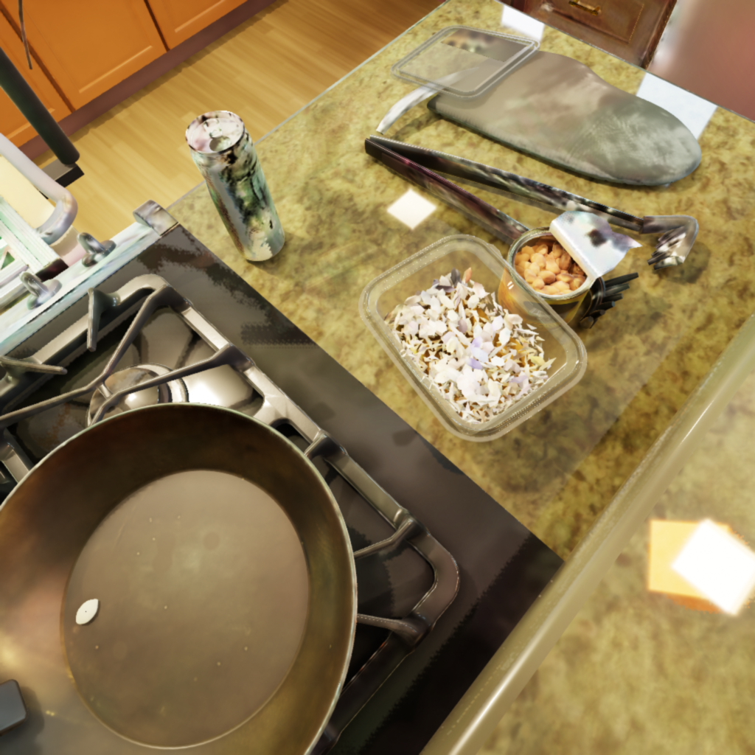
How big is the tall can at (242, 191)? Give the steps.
True span ≈ 15.3 cm
Endpoints: (205, 113), (273, 256)
Span in the image = √((273 - 205)² + (256 - 113)²) = 158 px
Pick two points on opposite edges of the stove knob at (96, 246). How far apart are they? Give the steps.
True span ≈ 3.8 cm
Endpoints: (84, 249), (115, 243)
Span in the image = √((115 - 84)² + (249 - 243)²) = 32 px
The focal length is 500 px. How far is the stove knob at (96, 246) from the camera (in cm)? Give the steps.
Distance = focal length · true span / span in the image = 500 · 3.8 / 32 = 59.4 cm
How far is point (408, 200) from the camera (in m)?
0.598
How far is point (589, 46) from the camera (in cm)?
68.8
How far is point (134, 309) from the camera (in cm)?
55.6
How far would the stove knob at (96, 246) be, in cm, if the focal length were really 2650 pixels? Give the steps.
Distance = focal length · true span / span in the image = 2650 · 3.8 / 32 = 314.7 cm
